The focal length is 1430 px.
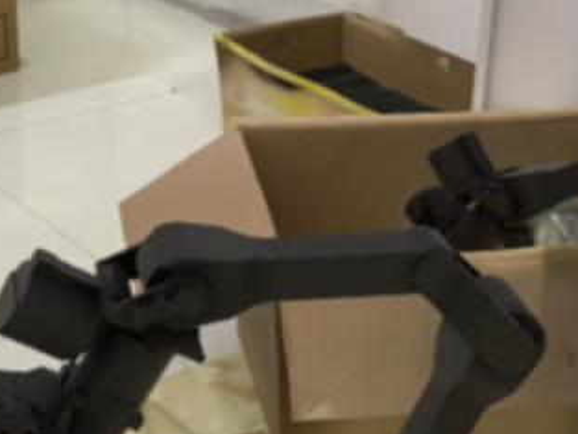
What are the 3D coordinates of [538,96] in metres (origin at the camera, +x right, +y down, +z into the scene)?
(0.331, -0.160, 1.918)

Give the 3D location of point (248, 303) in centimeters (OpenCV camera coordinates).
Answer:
(-2.9, 6.2, 102.6)

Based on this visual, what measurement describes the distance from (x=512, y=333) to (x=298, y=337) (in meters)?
0.39

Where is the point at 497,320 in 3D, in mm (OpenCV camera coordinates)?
(152, 75, 1057)

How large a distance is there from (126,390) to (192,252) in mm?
115

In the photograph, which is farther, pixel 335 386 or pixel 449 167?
pixel 449 167

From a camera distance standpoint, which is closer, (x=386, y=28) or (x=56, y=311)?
(x=56, y=311)

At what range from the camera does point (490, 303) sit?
1054mm

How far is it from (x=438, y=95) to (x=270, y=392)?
3.156 ft

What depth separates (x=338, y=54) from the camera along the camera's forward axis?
253.9 centimetres

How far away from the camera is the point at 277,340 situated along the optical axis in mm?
1461

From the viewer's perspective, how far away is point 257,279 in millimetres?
1024

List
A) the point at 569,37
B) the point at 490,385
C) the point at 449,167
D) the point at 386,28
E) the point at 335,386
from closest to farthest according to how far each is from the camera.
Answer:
1. the point at 490,385
2. the point at 335,386
3. the point at 449,167
4. the point at 569,37
5. the point at 386,28

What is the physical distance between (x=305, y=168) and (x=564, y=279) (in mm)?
400

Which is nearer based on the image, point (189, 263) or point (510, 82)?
point (189, 263)

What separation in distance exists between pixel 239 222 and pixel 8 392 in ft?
1.69

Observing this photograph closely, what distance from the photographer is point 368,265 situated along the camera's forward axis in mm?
1039

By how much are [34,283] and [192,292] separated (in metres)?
0.11

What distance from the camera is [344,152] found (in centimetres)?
173.7

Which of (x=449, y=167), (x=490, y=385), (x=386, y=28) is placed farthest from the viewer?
(x=386, y=28)

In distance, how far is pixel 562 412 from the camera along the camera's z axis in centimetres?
154.9

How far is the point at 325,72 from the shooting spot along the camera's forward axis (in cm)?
239.7

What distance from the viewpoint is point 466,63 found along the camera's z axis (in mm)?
2335
